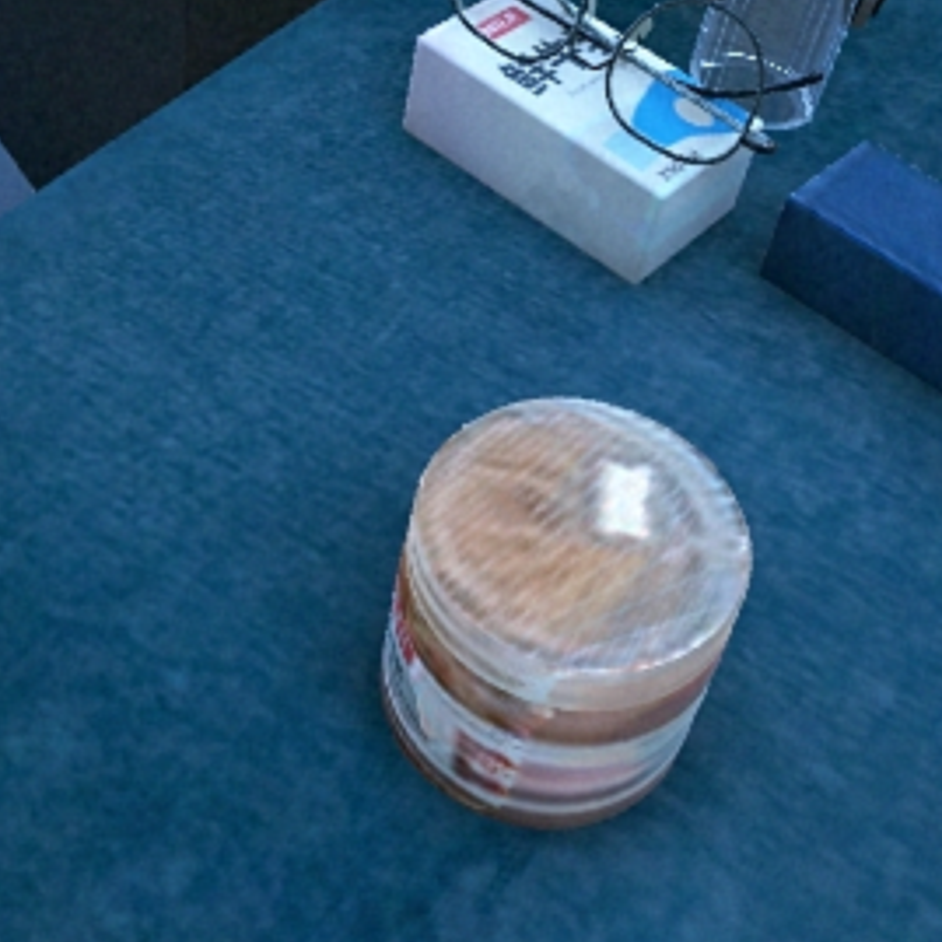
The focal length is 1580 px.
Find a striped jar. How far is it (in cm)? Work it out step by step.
Pixel: (607, 751)
Edges: (382, 659), (675, 756)
Apparent size = √((675 - 382)² + (756 - 659)²) = 309 px
Real size ≈ 7.5 cm
Distance from the camera = focal length · real size / apparent size = 1580 · 7.5 / 309 = 38.3 cm
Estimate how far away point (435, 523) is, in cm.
35.5
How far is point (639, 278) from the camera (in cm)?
52.5
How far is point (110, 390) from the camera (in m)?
0.447
